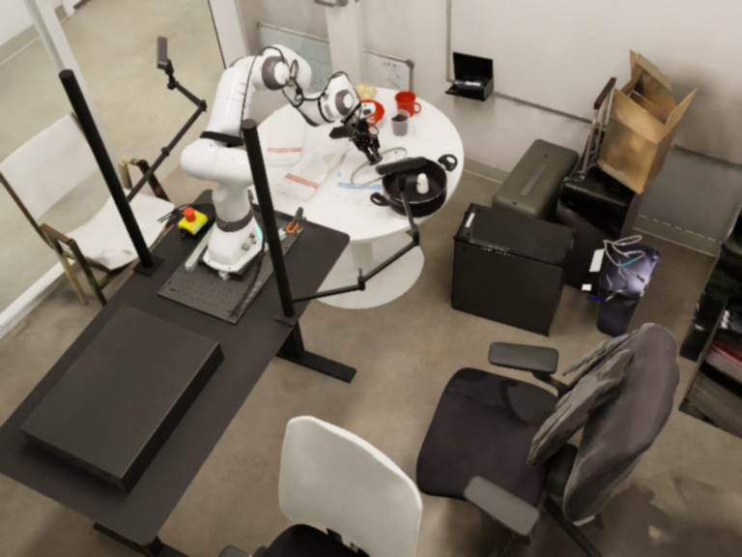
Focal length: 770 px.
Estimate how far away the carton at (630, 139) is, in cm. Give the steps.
Real size ≈ 43.6 cm
Edge pixels: (613, 177), (662, 71)
Size in pixels = sqrt((662 - 613)^2 + (177 - 71)^2) = 117 px
Distance from the camera = focal length * real size / size in pixels = 770 * 43.6 / 117 = 286.9 cm
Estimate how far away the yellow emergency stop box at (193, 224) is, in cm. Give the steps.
Real size ≈ 11.5 cm
Edge pixels: (180, 238), (204, 214)
Size in pixels = sqrt((204 - 180)^2 + (238 - 214)^2) = 34 px
Distance from the camera = focal length * real size / size in pixels = 770 * 11.5 / 34 = 260.4 cm
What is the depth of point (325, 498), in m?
2.094
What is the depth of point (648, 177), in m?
2.935
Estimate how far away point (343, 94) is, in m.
2.709
